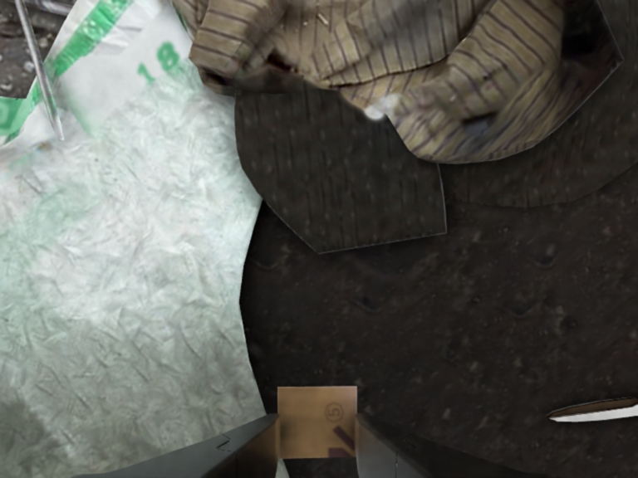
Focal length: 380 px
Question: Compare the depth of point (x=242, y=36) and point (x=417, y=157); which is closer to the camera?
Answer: Point (x=242, y=36).

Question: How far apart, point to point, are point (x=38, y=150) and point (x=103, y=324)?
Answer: 90 millimetres.

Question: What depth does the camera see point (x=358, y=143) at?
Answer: 176 millimetres.

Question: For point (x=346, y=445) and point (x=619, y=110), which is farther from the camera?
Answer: Point (x=619, y=110).

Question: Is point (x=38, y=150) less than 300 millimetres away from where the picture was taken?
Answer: Yes.

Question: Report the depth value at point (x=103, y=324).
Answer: 192 millimetres.

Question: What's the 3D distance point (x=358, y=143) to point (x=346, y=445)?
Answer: 125 millimetres.

